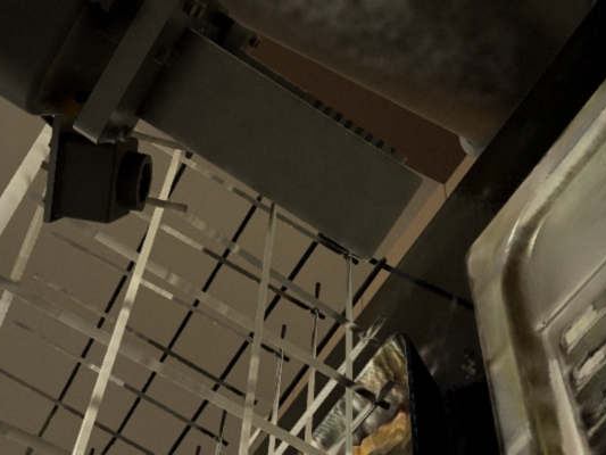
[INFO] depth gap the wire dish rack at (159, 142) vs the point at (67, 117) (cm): 12.9
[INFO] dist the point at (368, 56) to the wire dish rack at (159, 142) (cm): 27.5
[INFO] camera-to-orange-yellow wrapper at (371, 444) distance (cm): 47.1
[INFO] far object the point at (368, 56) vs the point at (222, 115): point at (368, 56)
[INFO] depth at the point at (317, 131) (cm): 19.5
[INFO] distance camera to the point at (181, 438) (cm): 63.1
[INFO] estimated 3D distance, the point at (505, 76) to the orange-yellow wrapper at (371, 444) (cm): 27.9
